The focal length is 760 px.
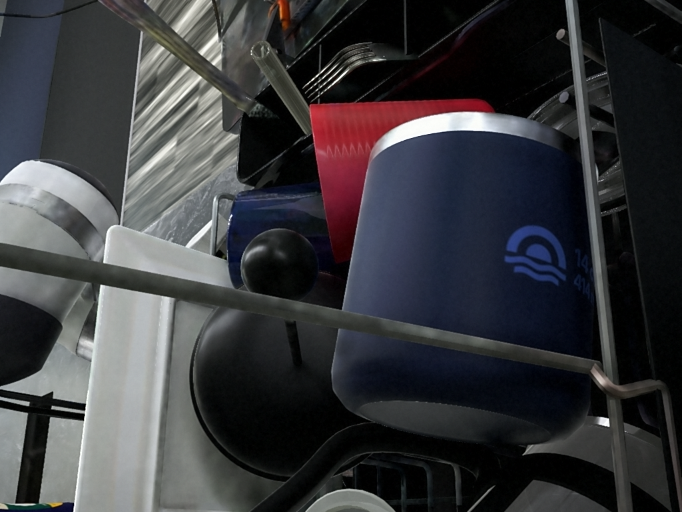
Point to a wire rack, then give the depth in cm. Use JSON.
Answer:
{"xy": [139, 282], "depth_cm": 15.4}

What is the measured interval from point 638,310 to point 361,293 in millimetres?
206

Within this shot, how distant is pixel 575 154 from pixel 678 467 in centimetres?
10.8

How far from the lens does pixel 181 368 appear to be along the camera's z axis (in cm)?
40.2

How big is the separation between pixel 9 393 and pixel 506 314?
0.413m

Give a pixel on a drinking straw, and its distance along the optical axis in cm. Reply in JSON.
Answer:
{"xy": [298, 103], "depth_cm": 39.3}

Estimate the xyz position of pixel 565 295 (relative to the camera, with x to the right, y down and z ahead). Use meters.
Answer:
(0.072, 0.013, 0.245)

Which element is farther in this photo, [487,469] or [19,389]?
[19,389]

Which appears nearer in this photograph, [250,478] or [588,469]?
[588,469]

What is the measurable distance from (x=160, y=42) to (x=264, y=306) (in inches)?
14.27

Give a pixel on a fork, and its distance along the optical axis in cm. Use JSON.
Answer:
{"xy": [382, 51], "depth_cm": 35.7}

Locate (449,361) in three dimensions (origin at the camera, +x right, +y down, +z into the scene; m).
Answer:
(0.033, 0.032, 0.228)

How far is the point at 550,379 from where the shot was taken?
0.761ft

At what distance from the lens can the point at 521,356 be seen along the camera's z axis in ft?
0.694

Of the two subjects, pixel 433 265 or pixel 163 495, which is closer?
pixel 433 265

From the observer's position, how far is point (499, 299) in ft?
0.771

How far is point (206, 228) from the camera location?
26.94 inches

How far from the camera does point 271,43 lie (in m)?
0.862

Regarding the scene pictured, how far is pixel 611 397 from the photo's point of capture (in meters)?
0.224

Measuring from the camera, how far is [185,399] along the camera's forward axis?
0.399m
